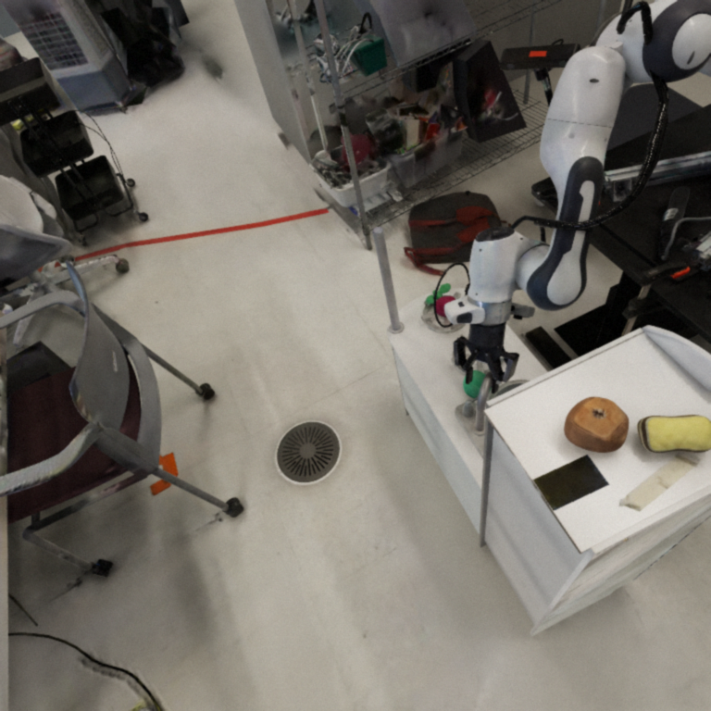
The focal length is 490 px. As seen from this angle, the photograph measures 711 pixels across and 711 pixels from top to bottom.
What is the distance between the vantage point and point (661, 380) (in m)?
0.748

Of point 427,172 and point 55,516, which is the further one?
point 427,172

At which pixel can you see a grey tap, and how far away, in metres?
[480, 427], 1.124 metres

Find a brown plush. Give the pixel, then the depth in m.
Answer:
(597, 423), 0.664 m

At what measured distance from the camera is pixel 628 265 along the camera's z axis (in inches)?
41.38

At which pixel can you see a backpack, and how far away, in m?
[430,220], 2.156 m

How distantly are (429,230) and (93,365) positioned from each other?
4.923 ft

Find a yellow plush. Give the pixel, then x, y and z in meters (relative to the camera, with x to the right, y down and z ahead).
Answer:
(686, 430), at (0.439, 0.099, 0.649)

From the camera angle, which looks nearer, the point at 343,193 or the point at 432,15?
the point at 432,15

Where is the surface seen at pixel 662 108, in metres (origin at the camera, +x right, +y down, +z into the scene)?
(0.468, -0.376, 0.745)

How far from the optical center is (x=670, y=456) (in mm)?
679

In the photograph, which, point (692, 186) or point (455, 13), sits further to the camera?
point (455, 13)

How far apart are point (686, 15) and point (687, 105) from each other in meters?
1.320

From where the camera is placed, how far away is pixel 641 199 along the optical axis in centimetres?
114.2

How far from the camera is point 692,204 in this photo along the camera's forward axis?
1.104 m

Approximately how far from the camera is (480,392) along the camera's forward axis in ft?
3.437

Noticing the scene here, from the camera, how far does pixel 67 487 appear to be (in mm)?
1311

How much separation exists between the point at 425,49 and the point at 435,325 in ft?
3.536

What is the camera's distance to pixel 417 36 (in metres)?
1.712

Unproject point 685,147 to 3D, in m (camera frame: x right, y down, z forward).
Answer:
(0.828, -0.521, 1.226)

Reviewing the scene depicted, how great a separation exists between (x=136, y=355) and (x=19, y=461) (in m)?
0.434
